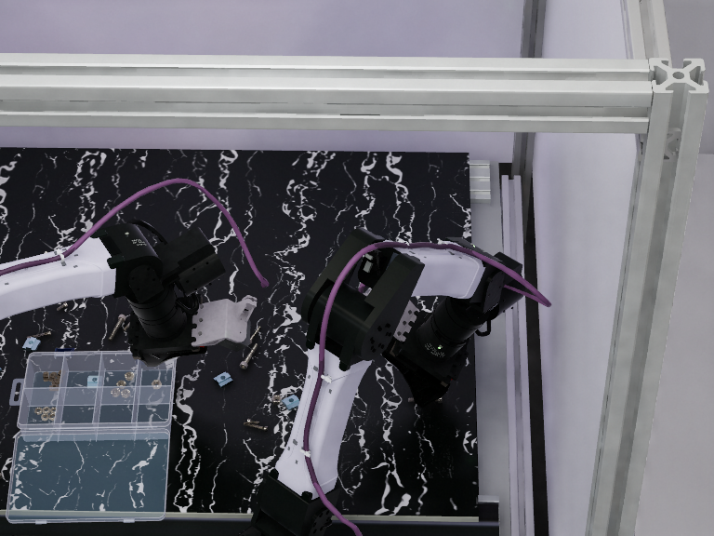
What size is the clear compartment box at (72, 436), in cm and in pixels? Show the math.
Actual size ≈ 20.5 cm
Edges: (16, 435), (170, 440)
Size in the image = √((170 - 16)² + (440 - 435)²) = 154 px
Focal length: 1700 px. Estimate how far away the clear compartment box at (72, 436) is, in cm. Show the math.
Depth = focal length · actual size / size in the image = 1700 · 20.5 / 154 = 226.3 cm
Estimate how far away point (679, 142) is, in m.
1.26
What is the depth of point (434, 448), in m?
2.26
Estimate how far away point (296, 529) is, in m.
2.01
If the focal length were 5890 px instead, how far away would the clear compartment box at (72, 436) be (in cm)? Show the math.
Depth = focal length · actual size / size in the image = 5890 · 20.5 / 154 = 784.1 cm
